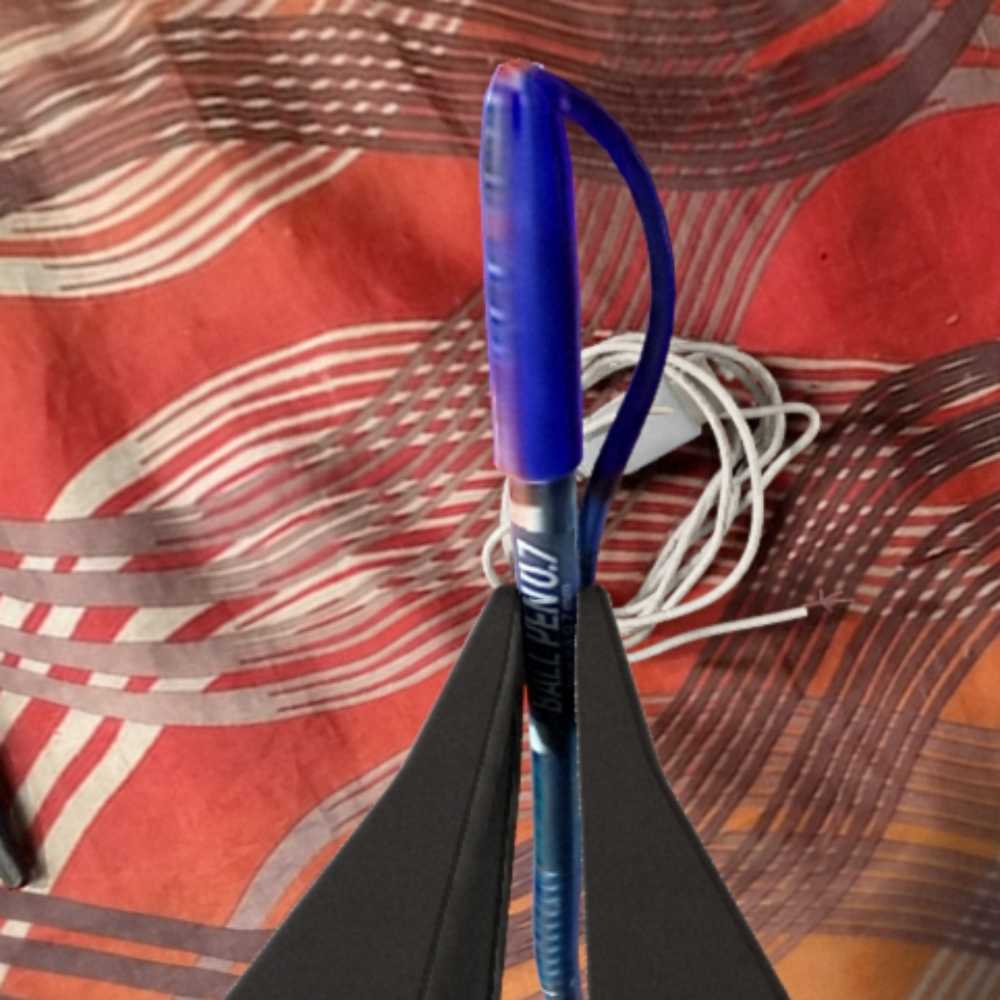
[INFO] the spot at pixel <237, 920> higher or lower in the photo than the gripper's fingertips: Lower.
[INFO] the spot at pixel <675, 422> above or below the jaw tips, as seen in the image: Above.
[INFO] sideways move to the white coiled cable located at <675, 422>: Right by 22 mm.
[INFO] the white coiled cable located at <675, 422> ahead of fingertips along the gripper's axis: 73 mm.
